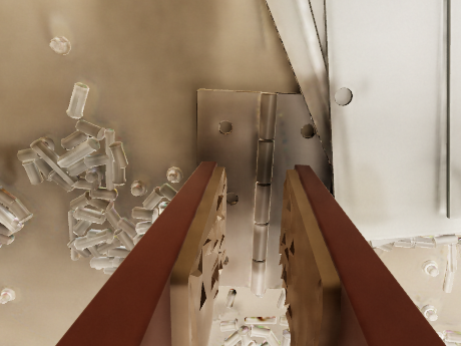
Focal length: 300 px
**tool tip to the spot at pixel (317, 27), in tool frame
Use mm.**
Right: 14 mm, up: 42 mm, forward: 7 mm.

**side-to-side offset of the spot at pixel (374, 208) from fingertips
Use mm.**
Right: 31 mm.

**Relative to my fingertips, how far to the side is the spot at pixel (291, 23)? Use mm.**
Right: 8 mm.

**As the gripper's camera sees it, which way, up or down, to aim at the spot at pixel (291, 23)?**
Up.

**Along the gripper's pointing direction, how far is the fingertip plane from the spot at pixel (374, 208)? Use mm.**
Approx. 6 mm.

